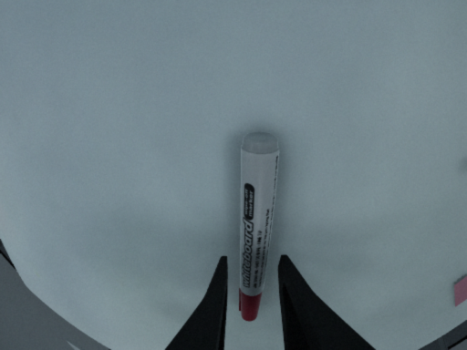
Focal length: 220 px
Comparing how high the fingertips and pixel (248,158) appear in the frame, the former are lower.
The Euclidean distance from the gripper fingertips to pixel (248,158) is 6 cm.
